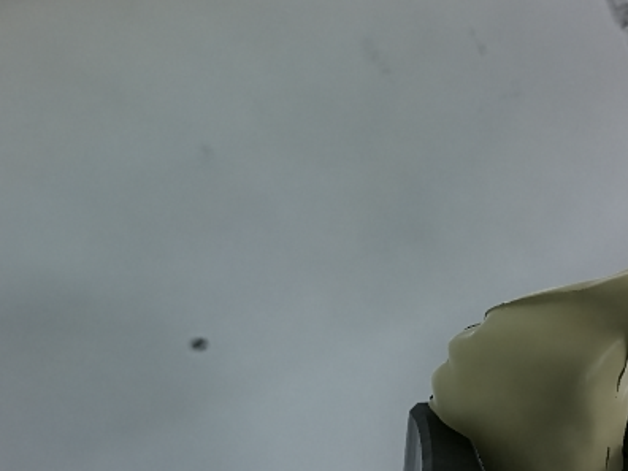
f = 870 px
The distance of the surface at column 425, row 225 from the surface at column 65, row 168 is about 2.6 inches.
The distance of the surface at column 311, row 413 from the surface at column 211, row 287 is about 1.2 inches.
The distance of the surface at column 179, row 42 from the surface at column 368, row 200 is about 1.8 inches.
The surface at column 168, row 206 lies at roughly 6.2 inches from the camera.
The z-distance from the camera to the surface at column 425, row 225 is 6.5 inches.
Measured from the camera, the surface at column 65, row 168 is 6.1 inches away.
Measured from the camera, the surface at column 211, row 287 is 6.3 inches away.
